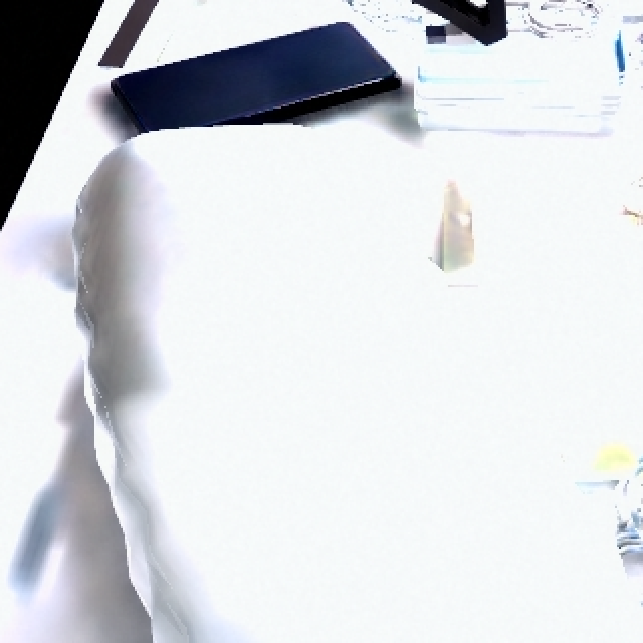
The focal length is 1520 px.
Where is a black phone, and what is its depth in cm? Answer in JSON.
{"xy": [336, 49], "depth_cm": 96.6}
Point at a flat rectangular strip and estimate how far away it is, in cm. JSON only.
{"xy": [115, 57], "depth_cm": 96.9}
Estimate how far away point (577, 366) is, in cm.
76.2
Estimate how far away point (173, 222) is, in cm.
74.5
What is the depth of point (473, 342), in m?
0.690
